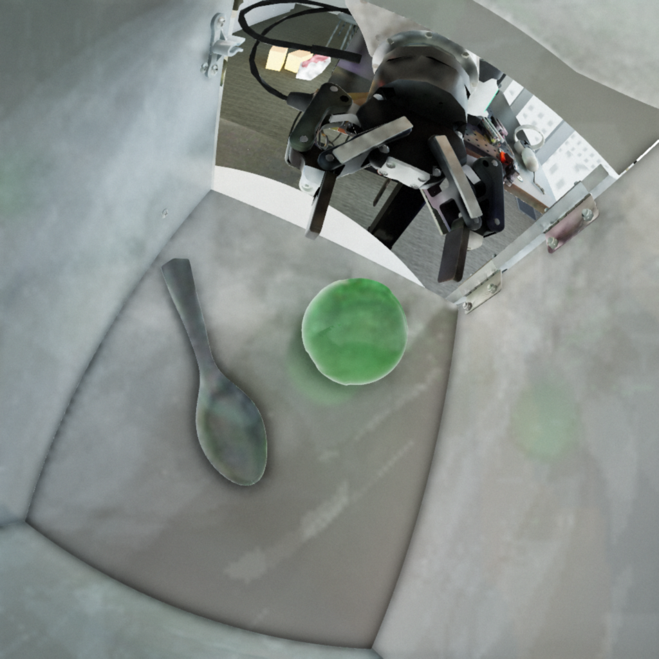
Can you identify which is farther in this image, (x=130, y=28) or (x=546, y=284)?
(x=546, y=284)

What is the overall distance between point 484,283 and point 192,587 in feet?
0.979

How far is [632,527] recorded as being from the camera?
0.209ft

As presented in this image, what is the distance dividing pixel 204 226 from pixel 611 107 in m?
0.277

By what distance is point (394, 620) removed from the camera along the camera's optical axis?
0.485 ft

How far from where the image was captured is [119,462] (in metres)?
0.152

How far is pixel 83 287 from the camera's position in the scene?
0.136 metres

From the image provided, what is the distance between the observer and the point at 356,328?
170mm

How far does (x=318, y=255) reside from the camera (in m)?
0.250

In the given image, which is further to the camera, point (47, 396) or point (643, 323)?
point (47, 396)

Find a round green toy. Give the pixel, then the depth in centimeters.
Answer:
(374, 333), 17.0 centimeters

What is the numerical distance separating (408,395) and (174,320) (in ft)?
0.552

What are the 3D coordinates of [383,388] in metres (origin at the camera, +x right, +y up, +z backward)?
(0.038, -0.041, -0.223)

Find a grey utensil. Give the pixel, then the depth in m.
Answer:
(226, 427), 0.179 m

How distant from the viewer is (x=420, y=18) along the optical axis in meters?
0.102

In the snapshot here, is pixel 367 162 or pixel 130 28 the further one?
pixel 367 162

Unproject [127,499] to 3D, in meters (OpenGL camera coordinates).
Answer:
(-0.116, -0.098, -0.145)

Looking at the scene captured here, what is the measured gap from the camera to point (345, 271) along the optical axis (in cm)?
25.2

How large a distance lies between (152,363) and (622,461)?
0.243m
